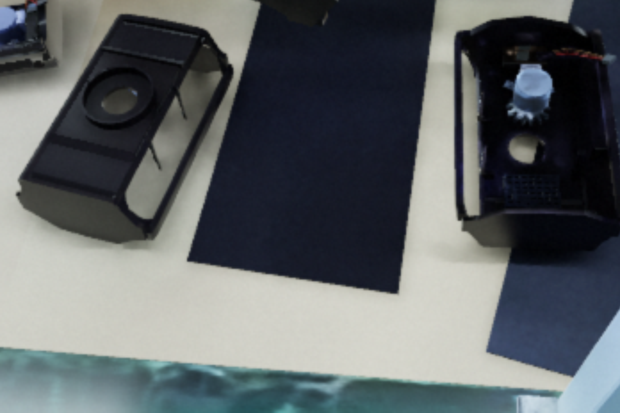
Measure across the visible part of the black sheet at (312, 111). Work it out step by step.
Physical span ≈ 16.6 cm
Endpoints: (233, 100), (420, 127)
Span in pixels = √((420 - 233)² + (127 - 100)²) = 189 px
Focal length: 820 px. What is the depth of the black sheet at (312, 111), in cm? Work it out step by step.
Distance from the camera = focal length × physical span / span in pixels = 820 × 16.6 / 189 = 72.0 cm
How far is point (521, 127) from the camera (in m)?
0.685
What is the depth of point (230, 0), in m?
0.806
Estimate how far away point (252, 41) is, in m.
0.770
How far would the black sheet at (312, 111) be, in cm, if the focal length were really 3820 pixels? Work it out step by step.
Distance from the camera = focal length × physical span / span in pixels = 3820 × 16.6 / 189 = 335.5 cm
